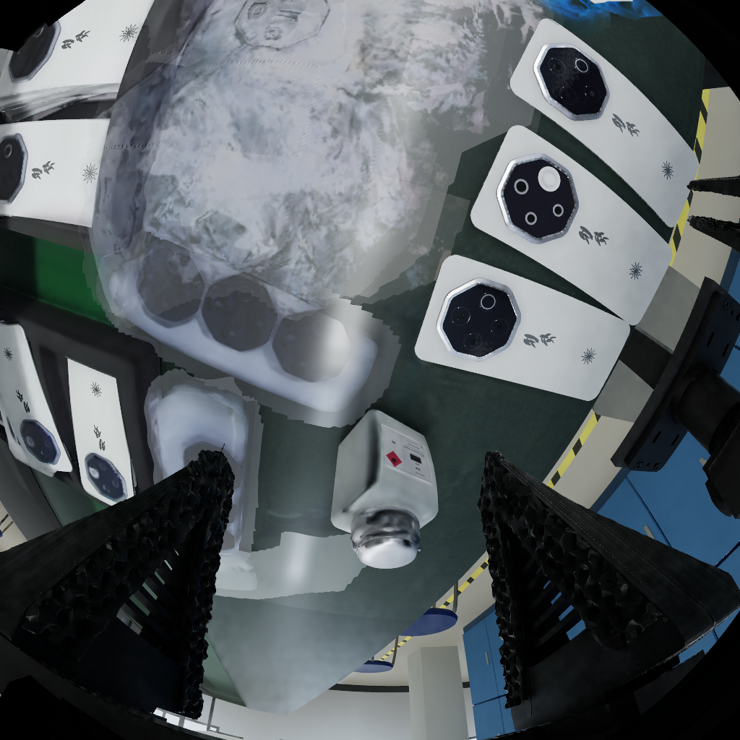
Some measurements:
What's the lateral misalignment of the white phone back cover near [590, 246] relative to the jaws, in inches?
6.2 in right to line up with the white phone back cover near [590, 246].
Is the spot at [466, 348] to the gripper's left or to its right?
The spot at [466, 348]? right.
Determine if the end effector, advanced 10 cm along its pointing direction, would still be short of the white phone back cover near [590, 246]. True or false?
True.
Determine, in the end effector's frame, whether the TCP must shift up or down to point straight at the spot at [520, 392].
In the gripper frame, pointing straight at the spot at [520, 392] requires the gripper to move down.
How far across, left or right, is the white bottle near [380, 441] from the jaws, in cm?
Roughly 1.2 cm right for the white bottle near [380, 441].
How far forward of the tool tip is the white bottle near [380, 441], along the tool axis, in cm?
9.6 cm forward.
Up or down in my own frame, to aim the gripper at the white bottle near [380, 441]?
For pointing at the white bottle near [380, 441], the required vertical shift in gripper coordinates is down.
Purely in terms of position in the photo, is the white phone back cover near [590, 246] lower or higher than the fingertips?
The white phone back cover near [590, 246] is higher in the photo.
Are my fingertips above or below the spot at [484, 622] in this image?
In the image, the fingertips are above the spot at [484, 622].
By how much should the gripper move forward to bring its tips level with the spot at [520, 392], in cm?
13.8 cm along the approach axis.
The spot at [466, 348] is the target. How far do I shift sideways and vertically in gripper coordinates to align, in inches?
Aligning the claw with the spot at [466, 348] in the gripper frame takes 2.8 in right and 0.8 in down.
